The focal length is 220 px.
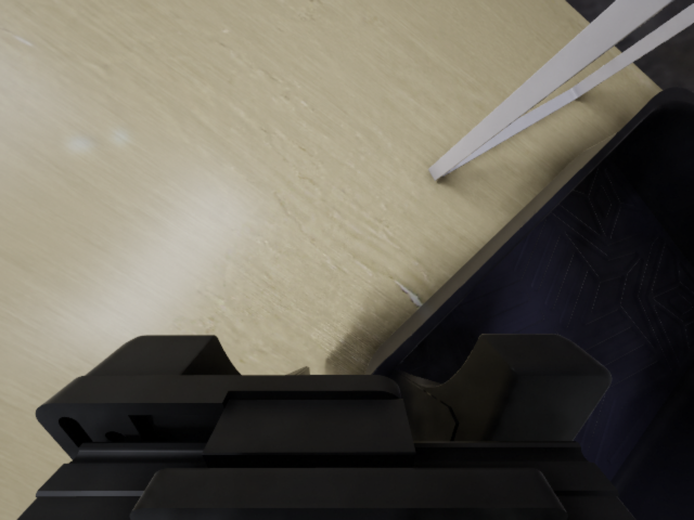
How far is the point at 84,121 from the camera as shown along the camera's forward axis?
0.162 m

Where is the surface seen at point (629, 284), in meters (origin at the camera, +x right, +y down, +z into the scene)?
(0.293, 0.025, 0.229)

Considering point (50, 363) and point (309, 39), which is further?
point (309, 39)

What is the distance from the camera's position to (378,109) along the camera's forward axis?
0.201 metres

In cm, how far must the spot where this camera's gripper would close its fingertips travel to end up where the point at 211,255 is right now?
13.2

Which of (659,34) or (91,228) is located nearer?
(91,228)

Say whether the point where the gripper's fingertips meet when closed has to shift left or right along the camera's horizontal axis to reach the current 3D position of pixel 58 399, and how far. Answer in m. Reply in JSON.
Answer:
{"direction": "left", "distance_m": 0.047}

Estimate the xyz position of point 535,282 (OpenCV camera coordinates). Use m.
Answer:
(0.179, 0.021, 0.210)

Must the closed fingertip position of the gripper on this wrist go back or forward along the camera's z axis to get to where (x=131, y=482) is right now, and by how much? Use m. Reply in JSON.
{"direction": "back", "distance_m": 0.118}

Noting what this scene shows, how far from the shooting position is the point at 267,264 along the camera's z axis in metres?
0.174

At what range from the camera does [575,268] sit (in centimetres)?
22.0

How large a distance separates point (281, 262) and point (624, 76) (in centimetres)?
43.4

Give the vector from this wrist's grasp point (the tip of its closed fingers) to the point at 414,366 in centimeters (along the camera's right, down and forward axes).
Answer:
(5.6, 1.3, 3.4)

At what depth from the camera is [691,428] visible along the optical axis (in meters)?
0.204

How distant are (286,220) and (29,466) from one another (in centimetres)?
22.8

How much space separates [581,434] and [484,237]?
0.205 m

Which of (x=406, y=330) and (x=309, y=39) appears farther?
(x=309, y=39)

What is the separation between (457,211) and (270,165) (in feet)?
0.556

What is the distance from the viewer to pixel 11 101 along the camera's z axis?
0.156m

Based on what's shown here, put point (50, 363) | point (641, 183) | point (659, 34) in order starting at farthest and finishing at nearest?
point (641, 183) → point (659, 34) → point (50, 363)

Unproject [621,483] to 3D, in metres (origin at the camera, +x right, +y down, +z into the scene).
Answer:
(0.253, 0.206, 0.203)

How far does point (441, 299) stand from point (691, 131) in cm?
27.5

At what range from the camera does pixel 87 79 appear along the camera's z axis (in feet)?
0.541

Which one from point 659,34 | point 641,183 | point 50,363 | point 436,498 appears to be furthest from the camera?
point 641,183

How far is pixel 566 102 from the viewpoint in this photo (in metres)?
0.234

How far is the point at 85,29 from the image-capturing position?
16.7 centimetres

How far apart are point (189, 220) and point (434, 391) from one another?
0.191 m
